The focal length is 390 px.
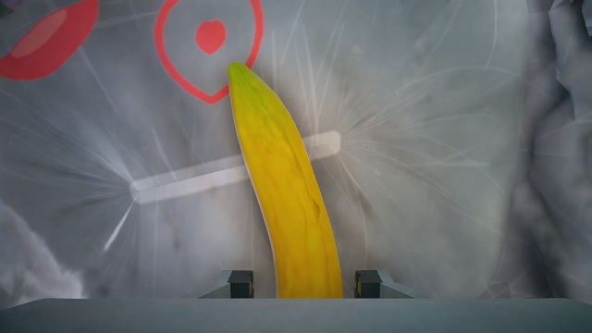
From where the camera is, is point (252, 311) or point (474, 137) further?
point (474, 137)

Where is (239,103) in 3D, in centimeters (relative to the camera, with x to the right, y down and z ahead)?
(-2.4, -2.6, 16.1)

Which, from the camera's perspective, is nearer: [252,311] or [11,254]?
[252,311]

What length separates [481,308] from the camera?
12.4cm

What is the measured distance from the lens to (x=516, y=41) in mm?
173

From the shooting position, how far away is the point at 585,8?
0.150 metres

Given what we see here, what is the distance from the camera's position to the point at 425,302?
128mm

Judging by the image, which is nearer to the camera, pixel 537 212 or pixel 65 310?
pixel 65 310

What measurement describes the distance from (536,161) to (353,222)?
85mm

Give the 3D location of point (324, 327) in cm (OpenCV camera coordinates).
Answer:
(0.8, 4.7, 11.3)

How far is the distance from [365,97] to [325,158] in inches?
1.32

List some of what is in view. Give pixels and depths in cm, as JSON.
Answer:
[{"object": "yellow banana", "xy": [299, 194], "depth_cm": 15.9}]

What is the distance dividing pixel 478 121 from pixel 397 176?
44 mm

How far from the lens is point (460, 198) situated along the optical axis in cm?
18.0

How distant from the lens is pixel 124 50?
0.582 feet

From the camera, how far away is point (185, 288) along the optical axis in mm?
187

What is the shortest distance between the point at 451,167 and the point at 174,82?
0.134 m

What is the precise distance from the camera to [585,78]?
15.2 centimetres
